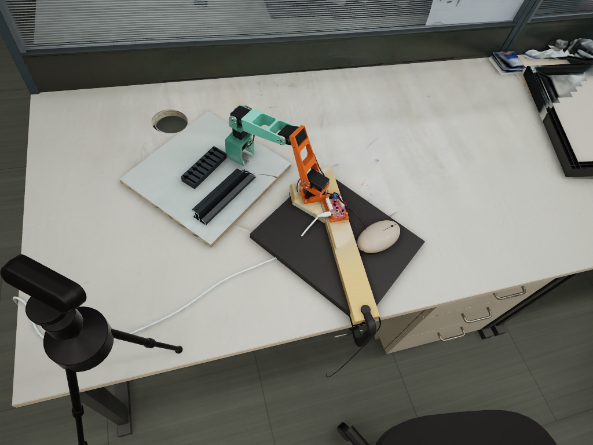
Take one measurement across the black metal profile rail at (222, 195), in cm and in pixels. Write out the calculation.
Physical size ≈ 16.7 cm
Opposite edges: (196, 219), (249, 171)
Apparent size = √((249 - 196)² + (219 - 171)²) = 72 px
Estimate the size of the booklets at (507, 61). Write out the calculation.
Physical size ≈ 8.8 cm
Opposite edges: (492, 63), (521, 61)
Apparent size = √((521 - 492)² + (63 - 61)²) = 29 px
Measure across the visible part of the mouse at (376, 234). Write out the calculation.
Physical size ≈ 6.5 cm
Opposite edges: (371, 224), (385, 250)
Apparent size = √((385 - 371)² + (250 - 224)²) = 30 px
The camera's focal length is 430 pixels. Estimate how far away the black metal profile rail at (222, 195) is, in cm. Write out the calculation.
Distance = focal length × physical size / apparent size = 430 × 16.7 / 72 = 99.7 cm
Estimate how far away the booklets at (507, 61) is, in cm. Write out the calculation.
Distance = focal length × physical size / apparent size = 430 × 8.8 / 29 = 130.5 cm
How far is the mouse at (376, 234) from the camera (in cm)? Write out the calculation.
Distance = focal length × physical size / apparent size = 430 × 6.5 / 30 = 93.2 cm
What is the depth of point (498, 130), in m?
1.21
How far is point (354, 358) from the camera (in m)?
1.56
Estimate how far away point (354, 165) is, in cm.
106.9
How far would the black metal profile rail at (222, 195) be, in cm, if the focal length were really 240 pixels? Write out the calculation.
Distance = focal length × physical size / apparent size = 240 × 16.7 / 72 = 55.7 cm
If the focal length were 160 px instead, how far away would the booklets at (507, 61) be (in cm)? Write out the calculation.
Distance = focal length × physical size / apparent size = 160 × 8.8 / 29 = 48.6 cm
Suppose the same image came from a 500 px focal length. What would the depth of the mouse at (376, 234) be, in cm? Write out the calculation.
Distance = focal length × physical size / apparent size = 500 × 6.5 / 30 = 108.3 cm
